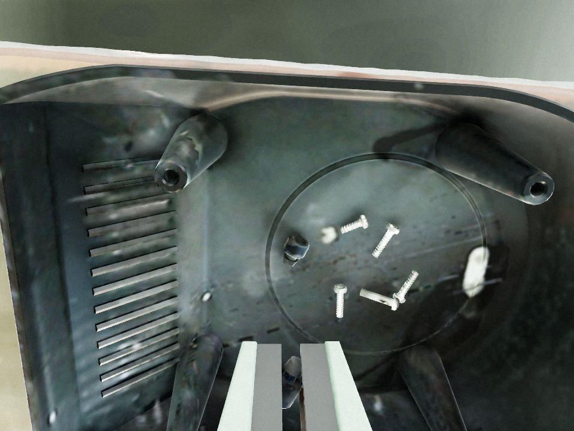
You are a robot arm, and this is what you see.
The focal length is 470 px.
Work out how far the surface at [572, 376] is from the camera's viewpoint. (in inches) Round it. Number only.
7
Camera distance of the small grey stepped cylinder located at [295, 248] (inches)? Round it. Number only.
7
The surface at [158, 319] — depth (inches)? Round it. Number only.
7
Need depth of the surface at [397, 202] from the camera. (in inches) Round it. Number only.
7
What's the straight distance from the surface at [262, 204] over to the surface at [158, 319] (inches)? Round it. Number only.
2
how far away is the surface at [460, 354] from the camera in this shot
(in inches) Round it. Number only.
8
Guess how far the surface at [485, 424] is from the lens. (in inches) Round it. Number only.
7
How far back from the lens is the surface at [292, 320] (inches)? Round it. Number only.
8
